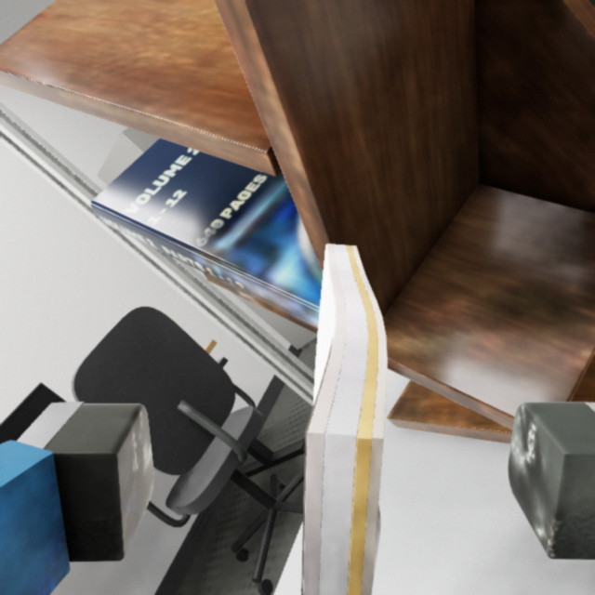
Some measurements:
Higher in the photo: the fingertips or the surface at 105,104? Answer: the surface at 105,104
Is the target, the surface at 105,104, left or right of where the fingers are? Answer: left
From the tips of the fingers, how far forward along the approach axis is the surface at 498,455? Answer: 0.205 m
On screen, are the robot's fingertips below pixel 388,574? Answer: no
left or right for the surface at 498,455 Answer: right
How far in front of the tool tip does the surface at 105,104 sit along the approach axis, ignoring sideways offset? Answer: 0.215 m
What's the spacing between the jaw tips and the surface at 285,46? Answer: 0.140 m
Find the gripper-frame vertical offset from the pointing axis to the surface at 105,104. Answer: up: 0.062 m
